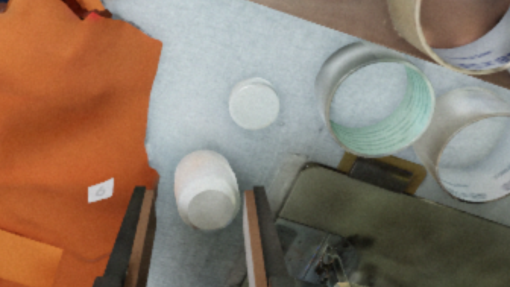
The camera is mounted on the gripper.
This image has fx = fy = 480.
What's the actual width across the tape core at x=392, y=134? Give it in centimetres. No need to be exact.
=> ~9 cm
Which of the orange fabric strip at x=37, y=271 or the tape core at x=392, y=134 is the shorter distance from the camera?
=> The tape core
